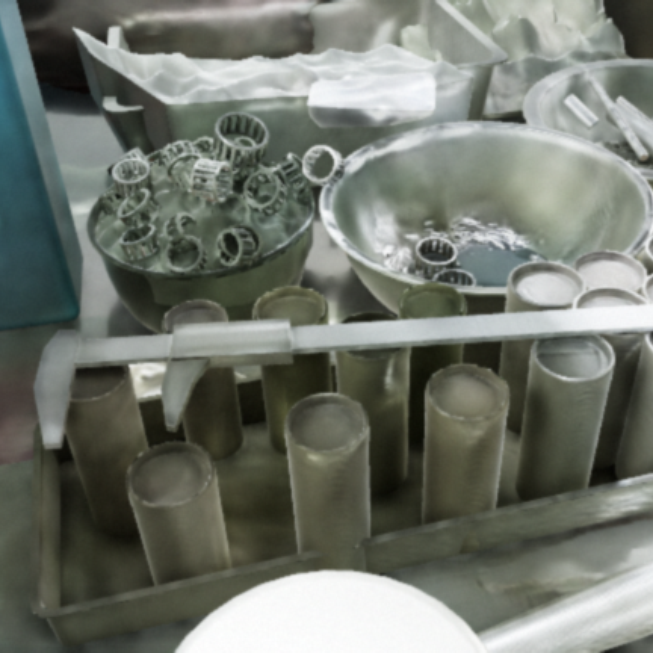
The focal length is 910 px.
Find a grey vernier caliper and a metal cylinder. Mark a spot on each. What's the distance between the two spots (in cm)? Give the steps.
Grey vernier caliper: at (203, 342), depth ≈ 42.4 cm
Metal cylinder: at (316, 433), depth ≈ 39.1 cm
Difference across the image ≈ 6.6 cm
Depth difference = 42.4 - 39.1 = 3.3 cm
Straight-line distance = √(difference across the image² + depth difference²) = √(6.6² + 3.3²) = 7.4 cm
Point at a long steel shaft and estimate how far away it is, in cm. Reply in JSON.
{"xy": [626, 605], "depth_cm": 40.1}
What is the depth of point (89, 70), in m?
0.721
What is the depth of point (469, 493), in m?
0.424
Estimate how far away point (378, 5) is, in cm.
87.4
